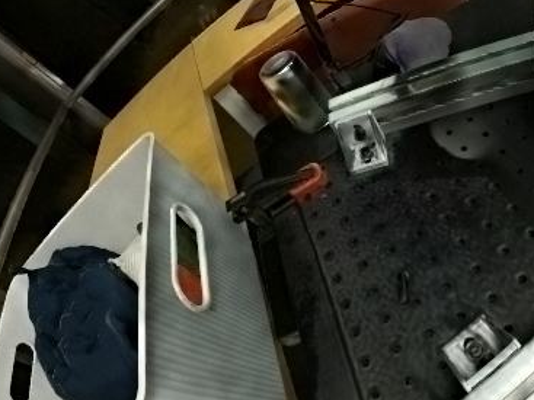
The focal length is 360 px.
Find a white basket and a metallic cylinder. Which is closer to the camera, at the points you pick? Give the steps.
White basket: pixel (192, 377), depth ≈ 20.7 cm
Metallic cylinder: pixel (285, 85), depth ≈ 37.8 cm
Depths: 20.7 < 37.8
Answer: white basket
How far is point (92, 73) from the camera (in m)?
1.115
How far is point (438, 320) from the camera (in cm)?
22.0
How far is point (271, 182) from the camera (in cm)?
36.2
